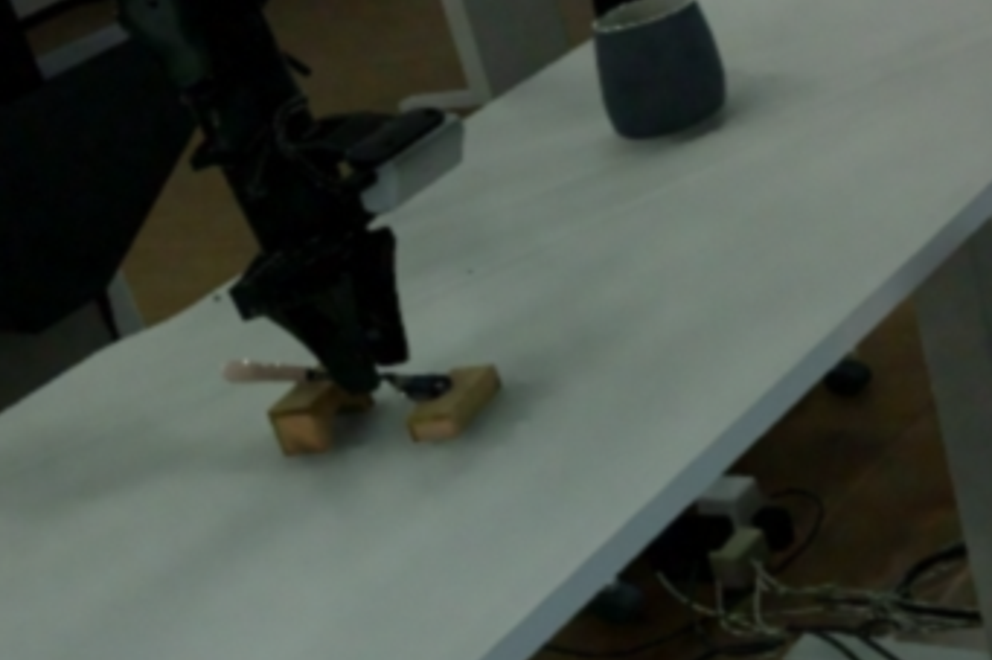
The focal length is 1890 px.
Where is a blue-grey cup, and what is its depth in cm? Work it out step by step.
Location: (638, 59)
Edges: (599, 86), (718, 46)
Size in pixels = sqrt((718 - 599)**2 + (86 - 46)**2) = 126 px
Physical size ~ 9.1 cm
Distance = focal length * physical size / size in pixels = 1890 * 9.1 / 126 = 136.5 cm
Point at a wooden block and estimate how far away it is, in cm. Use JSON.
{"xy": [466, 399], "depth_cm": 103.6}
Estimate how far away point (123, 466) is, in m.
1.145
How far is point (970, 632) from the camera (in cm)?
203.3
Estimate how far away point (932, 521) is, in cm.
231.6
